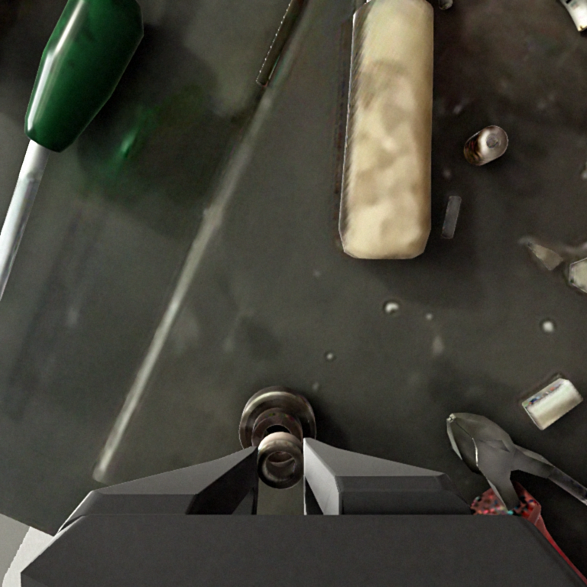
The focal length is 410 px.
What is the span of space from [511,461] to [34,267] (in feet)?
0.663

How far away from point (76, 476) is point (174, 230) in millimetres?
113

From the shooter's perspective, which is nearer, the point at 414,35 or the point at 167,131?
the point at 414,35

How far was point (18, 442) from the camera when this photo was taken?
17.4 centimetres

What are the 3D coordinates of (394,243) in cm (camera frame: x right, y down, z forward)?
(3.3, -1.6, 13.5)

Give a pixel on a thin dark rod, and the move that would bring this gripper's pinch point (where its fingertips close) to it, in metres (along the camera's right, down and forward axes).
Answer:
(280, 34), offset (-0.001, -0.151, 0.014)

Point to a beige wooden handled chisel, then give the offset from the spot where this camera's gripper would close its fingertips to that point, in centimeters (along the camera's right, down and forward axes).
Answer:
(397,163), offset (3.7, -9.7, -0.6)

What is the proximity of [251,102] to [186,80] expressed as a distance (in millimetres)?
26

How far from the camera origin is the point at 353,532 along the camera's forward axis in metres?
0.057

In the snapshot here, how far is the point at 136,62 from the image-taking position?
0.157 m

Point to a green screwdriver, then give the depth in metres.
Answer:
(80, 59), 0.135 metres

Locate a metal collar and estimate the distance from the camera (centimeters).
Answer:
(294, 446), 13.1 centimeters

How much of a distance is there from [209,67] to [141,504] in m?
0.152

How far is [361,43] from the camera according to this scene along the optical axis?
5.26 inches

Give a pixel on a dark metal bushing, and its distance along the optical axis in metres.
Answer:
(274, 418), 0.151 metres

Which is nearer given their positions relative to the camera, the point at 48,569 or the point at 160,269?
the point at 48,569

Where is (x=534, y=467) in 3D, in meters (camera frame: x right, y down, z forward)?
(0.093, 0.067, 0.158)

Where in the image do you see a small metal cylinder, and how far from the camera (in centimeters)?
(494,141), 14.9 centimeters

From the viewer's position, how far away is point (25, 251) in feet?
0.540

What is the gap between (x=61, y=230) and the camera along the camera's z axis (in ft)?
0.538

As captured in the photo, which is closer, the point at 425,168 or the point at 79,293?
the point at 425,168

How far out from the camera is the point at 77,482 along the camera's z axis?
0.580 ft

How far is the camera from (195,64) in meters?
0.157
